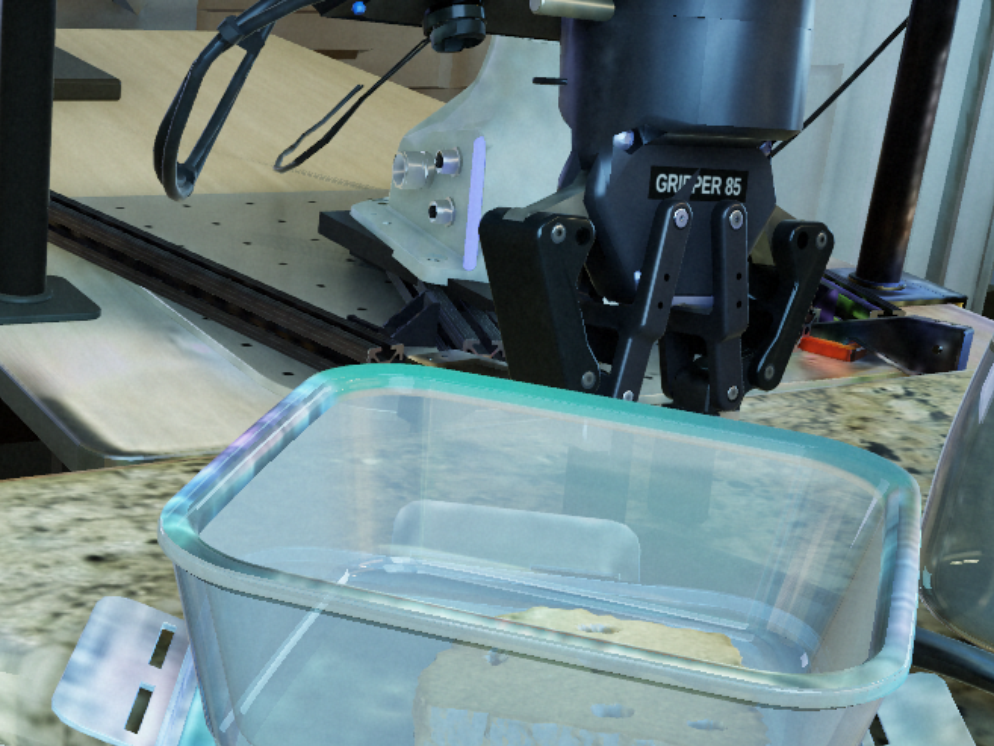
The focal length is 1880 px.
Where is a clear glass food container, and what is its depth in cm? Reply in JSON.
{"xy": [478, 506], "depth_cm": 53.1}
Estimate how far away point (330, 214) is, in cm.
119.7
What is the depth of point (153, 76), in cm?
182.2
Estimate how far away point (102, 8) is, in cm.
215.5
